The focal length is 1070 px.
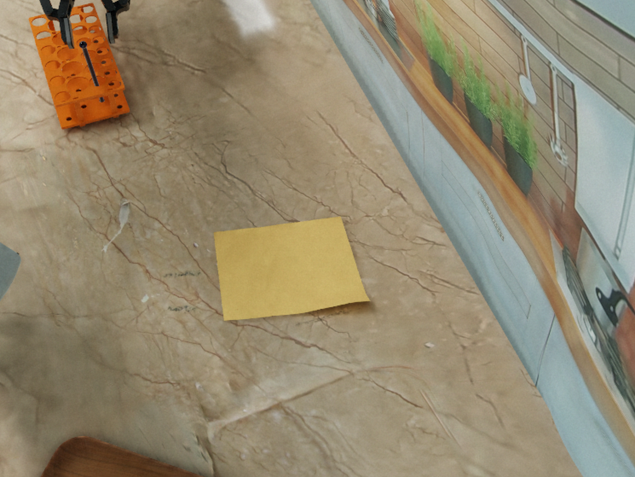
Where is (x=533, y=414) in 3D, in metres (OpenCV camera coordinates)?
(0.240, 0.195, 1.191)

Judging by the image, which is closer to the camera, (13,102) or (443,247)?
(443,247)

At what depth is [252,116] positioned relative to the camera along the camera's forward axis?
1.51 m

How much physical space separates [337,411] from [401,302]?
0.561 ft

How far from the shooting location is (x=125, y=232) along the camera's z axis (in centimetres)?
138.0

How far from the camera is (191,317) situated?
4.233ft

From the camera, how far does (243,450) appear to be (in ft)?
3.84

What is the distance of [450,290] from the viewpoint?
1.31 m

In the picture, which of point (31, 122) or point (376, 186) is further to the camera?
point (31, 122)

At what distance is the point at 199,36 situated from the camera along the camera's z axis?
1.63 m

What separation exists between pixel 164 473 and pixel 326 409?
0.19m

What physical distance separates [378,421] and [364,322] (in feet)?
0.45

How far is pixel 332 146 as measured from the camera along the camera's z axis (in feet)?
4.83

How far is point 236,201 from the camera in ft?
4.62

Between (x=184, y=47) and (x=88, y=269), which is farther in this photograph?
(x=184, y=47)

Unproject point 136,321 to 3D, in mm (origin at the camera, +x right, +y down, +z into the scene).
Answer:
(-217, 99, 1288)

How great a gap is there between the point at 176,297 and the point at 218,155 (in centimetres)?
24.5
